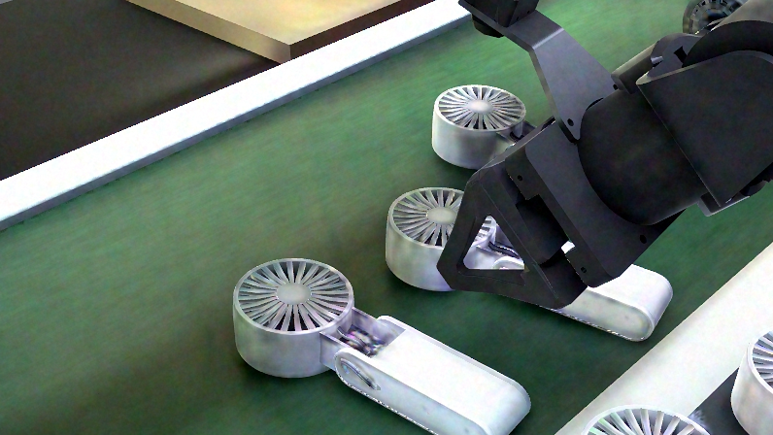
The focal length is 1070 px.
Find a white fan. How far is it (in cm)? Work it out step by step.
Location: (291, 314)
Edges: (233, 295), (530, 407)
Size in pixels = sqrt((530 - 233)^2 + (407 - 295)^2) = 317 px
True size ≈ 17.3 cm
Depth = focal length * true size / size in pixels = 1070 * 17.3 / 317 = 58.4 cm
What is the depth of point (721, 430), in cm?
54.3
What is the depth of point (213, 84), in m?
0.94
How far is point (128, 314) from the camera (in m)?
0.64
